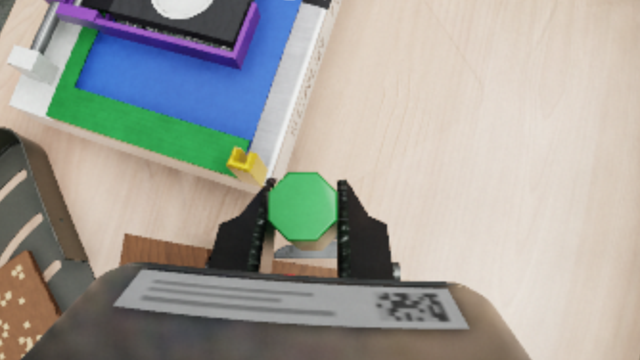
How much farther forward along the approach axis is the slotted corner shelf tray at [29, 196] than the fingertips?
(A) 9 centimetres
(B) 17 centimetres
Answer: B
How far forward of the tool tip is the blue panel at [165, 92], along the tool axis?
(A) 45 centimetres
(B) 16 centimetres
(C) 75 centimetres
(D) 27 centimetres
Answer: B
Find the gripper displacement, left-right and up-down in the camera view, that aligns it with the slotted corner shelf tray.
(A) 23 centimetres to the left; 12 centimetres up
(B) 23 centimetres to the right; 12 centimetres down
(C) 23 centimetres to the left; 12 centimetres down
(D) 23 centimetres to the right; 12 centimetres up
Answer: C
Side of the blue panel at [165, 92] with respect to the end effector: left or right?
(A) right
(B) left
Answer: B
